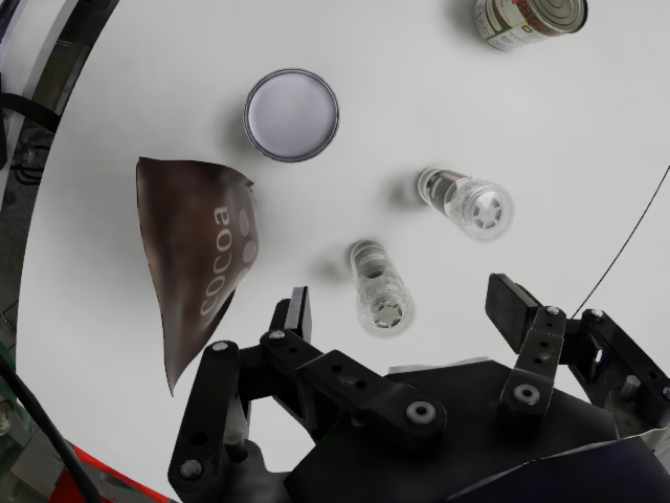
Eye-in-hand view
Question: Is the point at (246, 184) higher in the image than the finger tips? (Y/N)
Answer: Y

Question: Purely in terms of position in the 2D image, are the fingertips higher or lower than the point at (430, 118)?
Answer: lower

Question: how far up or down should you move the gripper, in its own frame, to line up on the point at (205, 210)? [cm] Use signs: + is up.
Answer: +2.4

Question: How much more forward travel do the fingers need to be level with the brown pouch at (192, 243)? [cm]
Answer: 6.0

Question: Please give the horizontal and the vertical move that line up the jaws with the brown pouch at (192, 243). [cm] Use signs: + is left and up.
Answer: (+12.8, +0.5)

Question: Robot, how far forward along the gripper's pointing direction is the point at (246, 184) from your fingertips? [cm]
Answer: 18.0

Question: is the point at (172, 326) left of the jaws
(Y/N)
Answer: Y

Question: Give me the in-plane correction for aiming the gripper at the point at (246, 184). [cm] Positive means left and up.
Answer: (+11.6, +2.6)

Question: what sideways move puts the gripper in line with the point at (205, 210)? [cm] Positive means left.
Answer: +12.1

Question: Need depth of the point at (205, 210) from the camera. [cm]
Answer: 23.0

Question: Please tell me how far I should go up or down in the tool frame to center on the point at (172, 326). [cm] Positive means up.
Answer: -4.0

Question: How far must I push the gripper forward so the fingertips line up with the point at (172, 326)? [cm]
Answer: 2.5

